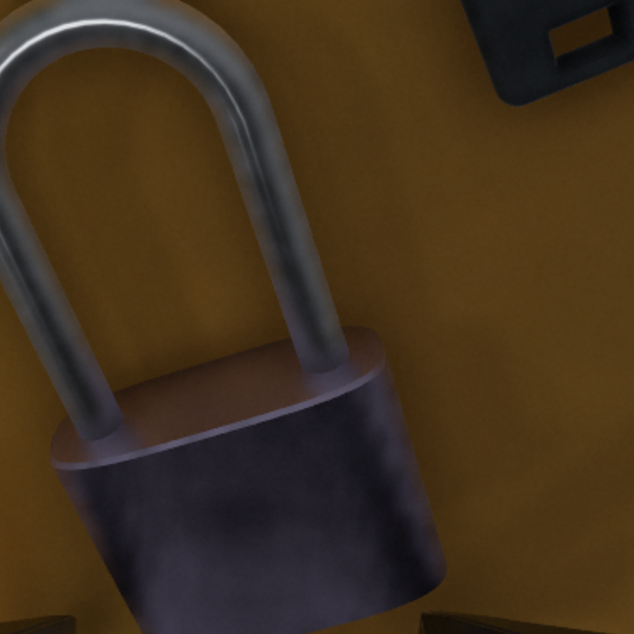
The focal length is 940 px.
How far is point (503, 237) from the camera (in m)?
0.14
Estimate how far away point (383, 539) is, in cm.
14.6
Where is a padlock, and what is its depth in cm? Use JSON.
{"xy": [262, 488], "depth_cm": 14.0}
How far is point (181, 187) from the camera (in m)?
0.14
